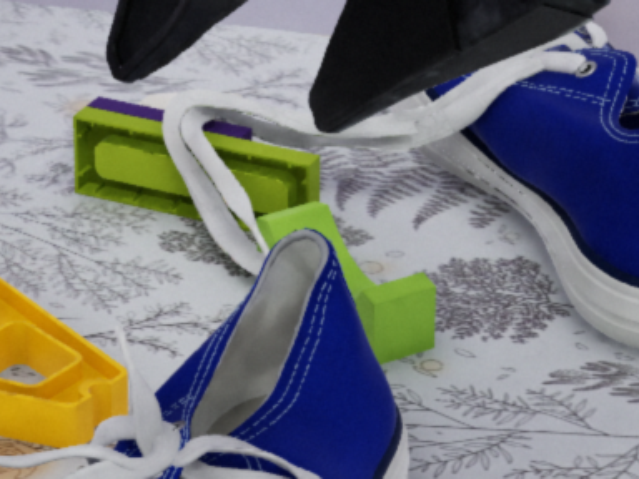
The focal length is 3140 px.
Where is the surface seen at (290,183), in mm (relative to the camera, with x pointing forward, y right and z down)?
(1127, -10, -20)

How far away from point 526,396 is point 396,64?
10.08 inches

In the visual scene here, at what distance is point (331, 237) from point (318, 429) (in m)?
0.176

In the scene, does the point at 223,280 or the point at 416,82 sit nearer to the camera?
the point at 416,82

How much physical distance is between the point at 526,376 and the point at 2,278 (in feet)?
0.633

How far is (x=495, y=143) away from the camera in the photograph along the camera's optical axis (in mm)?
1133

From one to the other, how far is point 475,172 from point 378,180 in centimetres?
3.8

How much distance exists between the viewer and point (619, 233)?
105.3 centimetres

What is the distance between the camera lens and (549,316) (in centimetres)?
108.5

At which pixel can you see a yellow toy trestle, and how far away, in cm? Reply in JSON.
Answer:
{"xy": [80, 381], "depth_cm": 102.3}

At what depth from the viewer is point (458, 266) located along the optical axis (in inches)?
43.98

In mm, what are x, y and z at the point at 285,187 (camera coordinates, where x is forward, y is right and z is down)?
(1124, -12, -19)

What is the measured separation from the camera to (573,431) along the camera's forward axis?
3.335 ft

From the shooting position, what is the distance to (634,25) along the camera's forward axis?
1.291 meters

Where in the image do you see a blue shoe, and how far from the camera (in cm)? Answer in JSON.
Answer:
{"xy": [242, 416], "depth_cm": 98.7}

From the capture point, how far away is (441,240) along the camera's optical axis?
1.135m

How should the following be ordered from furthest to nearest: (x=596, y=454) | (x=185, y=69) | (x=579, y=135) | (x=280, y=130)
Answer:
(x=185, y=69), (x=280, y=130), (x=579, y=135), (x=596, y=454)

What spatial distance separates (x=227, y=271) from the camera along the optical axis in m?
1.112

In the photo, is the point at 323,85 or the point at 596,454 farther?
the point at 596,454
